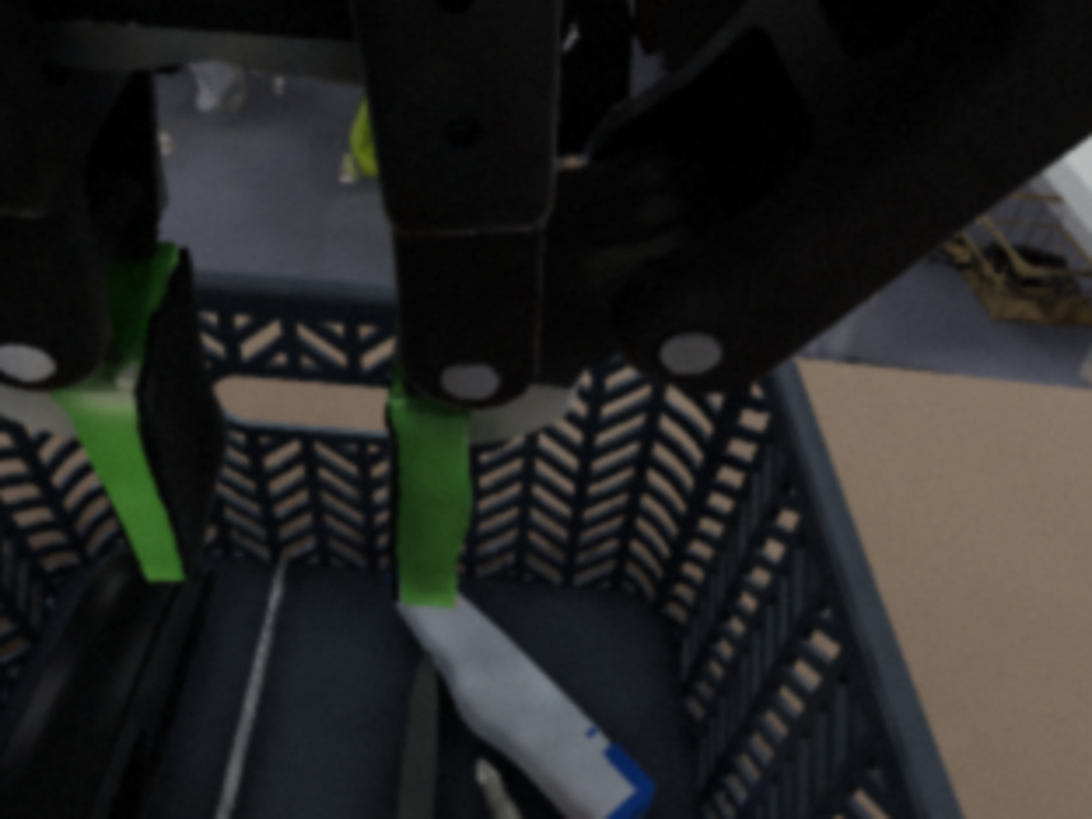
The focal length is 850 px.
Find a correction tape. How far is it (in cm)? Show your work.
Pixel: (516, 726)
Opposite edges: (486, 741), (546, 679)
Size in the image = √((546 - 486)² + (741 - 679)²) = 86 px
Physical size ≈ 2.5 cm
Depth = focal length × physical size / size in the image = 850 × 2.5 / 86 = 24.7 cm
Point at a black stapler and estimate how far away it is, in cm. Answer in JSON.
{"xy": [64, 810], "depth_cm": 19.3}
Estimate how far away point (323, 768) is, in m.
0.252
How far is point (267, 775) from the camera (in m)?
0.250
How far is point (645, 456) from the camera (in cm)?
25.8
